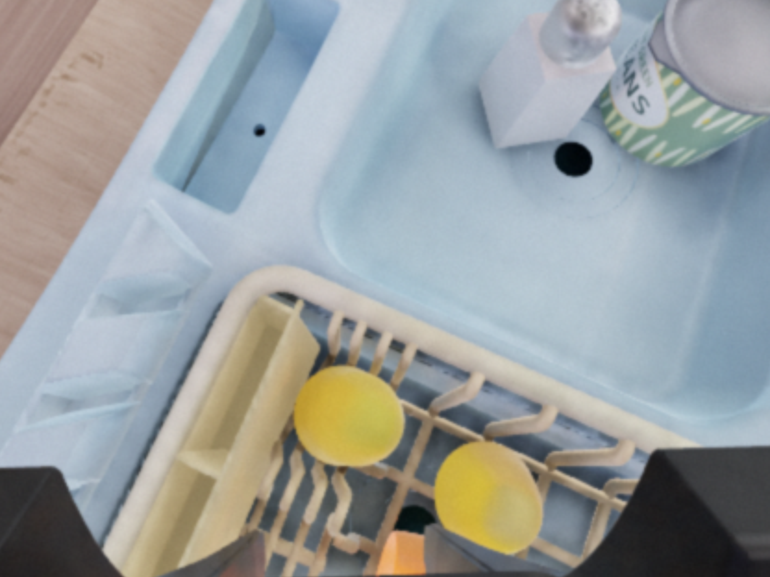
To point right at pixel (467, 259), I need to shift 2 inches to the right and 1 inch up.
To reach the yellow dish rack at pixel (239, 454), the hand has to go left.
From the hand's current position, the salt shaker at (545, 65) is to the right.
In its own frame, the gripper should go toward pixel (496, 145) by 3 inches to the right and 3 inches up.
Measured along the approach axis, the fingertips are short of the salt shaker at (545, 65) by 4 inches.
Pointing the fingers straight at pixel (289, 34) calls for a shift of 1 inch to the left and 5 inches up.
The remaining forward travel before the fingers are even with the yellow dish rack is 1 inch.
